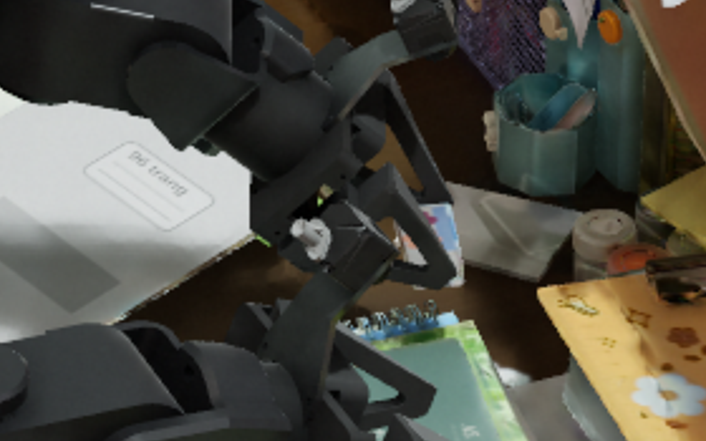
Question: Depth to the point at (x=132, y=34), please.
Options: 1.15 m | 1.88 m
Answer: 1.88 m

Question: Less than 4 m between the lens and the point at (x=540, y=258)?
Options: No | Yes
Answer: Yes

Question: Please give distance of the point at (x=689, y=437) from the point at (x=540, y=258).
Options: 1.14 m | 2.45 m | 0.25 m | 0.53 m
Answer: 0.25 m

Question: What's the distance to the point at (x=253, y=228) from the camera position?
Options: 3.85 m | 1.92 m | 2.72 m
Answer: 1.92 m

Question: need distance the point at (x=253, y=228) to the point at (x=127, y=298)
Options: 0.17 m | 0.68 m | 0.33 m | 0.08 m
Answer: 0.17 m

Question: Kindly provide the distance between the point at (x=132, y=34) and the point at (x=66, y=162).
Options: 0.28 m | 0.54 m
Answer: 0.28 m

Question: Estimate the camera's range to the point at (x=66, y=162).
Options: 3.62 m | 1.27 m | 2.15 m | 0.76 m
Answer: 2.15 m

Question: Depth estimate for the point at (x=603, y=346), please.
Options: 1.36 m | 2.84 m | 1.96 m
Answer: 1.96 m

